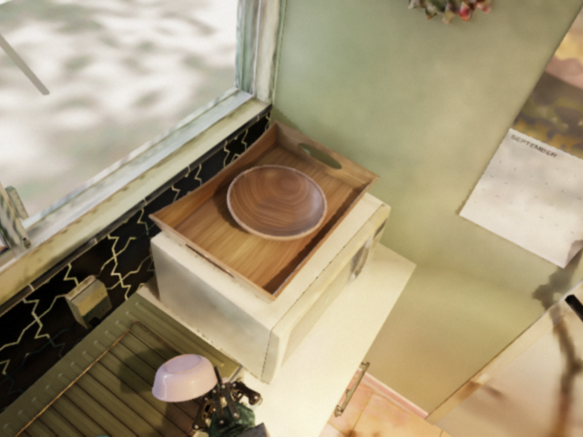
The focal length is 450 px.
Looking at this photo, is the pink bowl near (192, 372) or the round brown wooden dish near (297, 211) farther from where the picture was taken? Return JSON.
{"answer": "round brown wooden dish"}
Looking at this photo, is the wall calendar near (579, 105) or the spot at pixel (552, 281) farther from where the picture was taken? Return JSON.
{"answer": "spot at pixel (552, 281)"}
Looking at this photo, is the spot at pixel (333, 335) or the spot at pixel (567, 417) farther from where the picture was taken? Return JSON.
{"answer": "spot at pixel (567, 417)"}
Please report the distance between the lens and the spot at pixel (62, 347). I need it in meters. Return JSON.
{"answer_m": 1.137}
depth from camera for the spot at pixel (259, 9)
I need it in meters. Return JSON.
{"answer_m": 1.235}
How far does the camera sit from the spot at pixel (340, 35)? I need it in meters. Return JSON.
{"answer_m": 1.159}
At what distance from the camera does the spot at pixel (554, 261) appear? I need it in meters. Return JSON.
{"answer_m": 1.166}
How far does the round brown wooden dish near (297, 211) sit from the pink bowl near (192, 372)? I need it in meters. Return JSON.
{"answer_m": 0.512}
